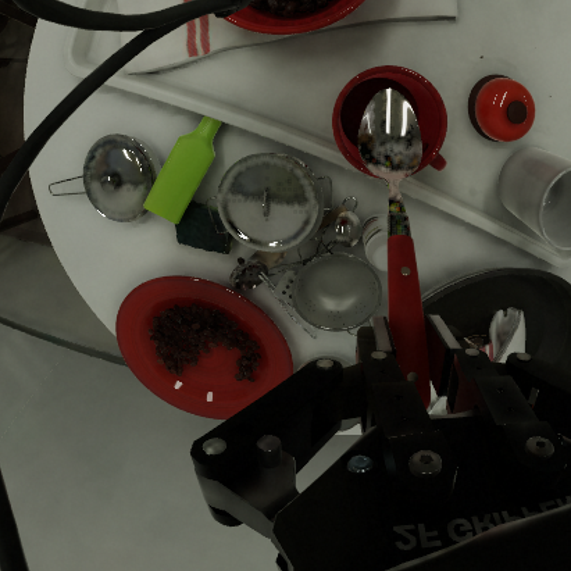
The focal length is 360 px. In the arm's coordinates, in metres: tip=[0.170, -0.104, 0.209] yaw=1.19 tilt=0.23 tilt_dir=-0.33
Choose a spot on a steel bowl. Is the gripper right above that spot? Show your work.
Steel bowl: pixel (323, 293)
Where the gripper would land: (365, 193)
Gap right in the picture ≈ -0.045 m
Gap up in the picture ≈ -0.118 m
Picture right, in the arm's axes = (cos(yaw), sin(yaw)) = (cos(1.19), sin(1.19)) = (0.372, 0.928)
Picture up, in the arm's axes = (-sin(yaw), cos(yaw)) = (-0.928, 0.372)
Move = gap right × picture right + gap up × picture up = -0.045 × (0.372, 0.928) + (-0.118) × (-0.928, 0.372) = (0.093, -0.086) m
Target = tip + move = (0.170, -0.104) + (0.093, -0.086) = (0.263, -0.190) m
Length of the move = √(0.093² + (-0.086)²) = 0.127 m
Lined up (within 0.02 m)? 0.127 ≥ 0.02, so no
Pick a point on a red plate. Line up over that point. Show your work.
Red plate: pixel (153, 298)
Where the gripper would land: (365, 193)
Gap right in the picture ≈ -0.260 m
Gap up in the picture ≈ -0.127 m
Picture right, in the arm's axes = (cos(yaw), sin(yaw)) = (cos(1.19), sin(1.19)) = (0.372, 0.928)
Picture up, in the arm's axes = (-sin(yaw), cos(yaw)) = (-0.928, 0.372)
Move = gap right × picture right + gap up × picture up = -0.260 × (0.372, 0.928) + (-0.127) × (-0.928, 0.372) = (0.021, -0.289) m
Target = tip + move = (0.170, -0.104) + (0.021, -0.289) = (0.191, -0.393) m
Length of the move = √(0.021² + (-0.289)²) = 0.290 m
Lined up already (within 0.02 m)? 0.290 ≥ 0.02, so no
